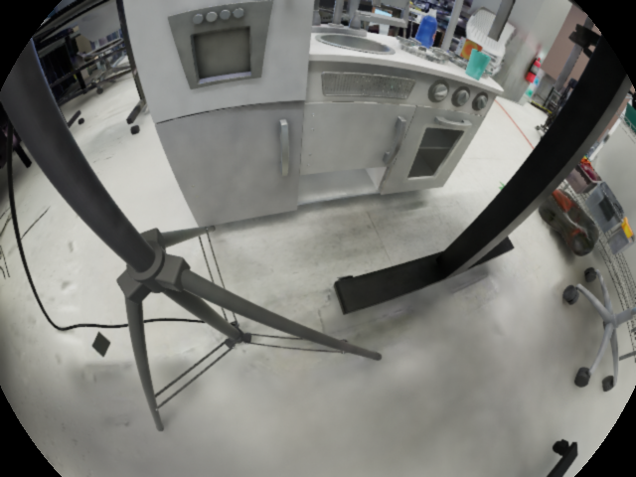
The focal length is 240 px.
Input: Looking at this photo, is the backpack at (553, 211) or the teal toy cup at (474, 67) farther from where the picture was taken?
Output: backpack
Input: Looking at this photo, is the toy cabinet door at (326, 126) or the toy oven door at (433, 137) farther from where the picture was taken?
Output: toy oven door
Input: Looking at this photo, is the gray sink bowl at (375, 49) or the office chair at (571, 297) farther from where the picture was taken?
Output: office chair
